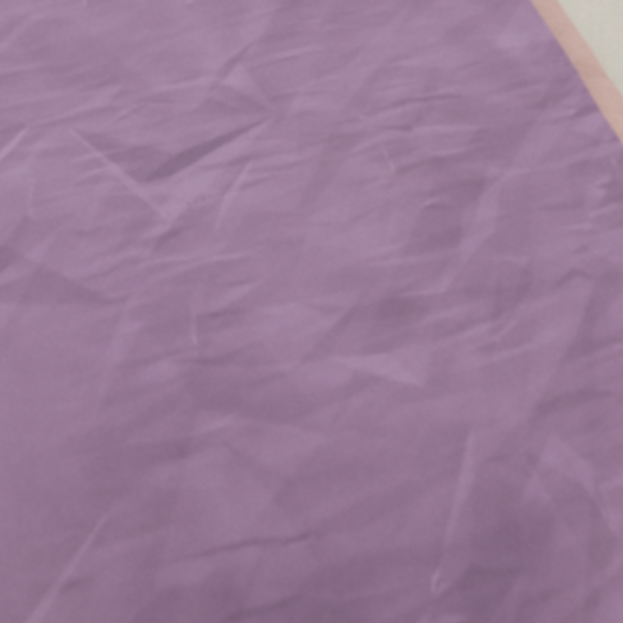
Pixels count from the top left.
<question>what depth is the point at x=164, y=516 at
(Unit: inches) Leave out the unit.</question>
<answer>7.0</answer>
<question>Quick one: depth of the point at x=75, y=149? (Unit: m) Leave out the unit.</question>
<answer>0.250</answer>
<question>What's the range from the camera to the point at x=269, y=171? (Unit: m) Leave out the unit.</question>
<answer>0.243</answer>
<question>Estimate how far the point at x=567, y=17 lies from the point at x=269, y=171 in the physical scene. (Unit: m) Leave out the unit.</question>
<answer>0.135</answer>
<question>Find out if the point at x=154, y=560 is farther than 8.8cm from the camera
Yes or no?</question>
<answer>Yes.</answer>
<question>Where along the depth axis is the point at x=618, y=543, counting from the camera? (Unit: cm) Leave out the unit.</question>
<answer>17.3</answer>
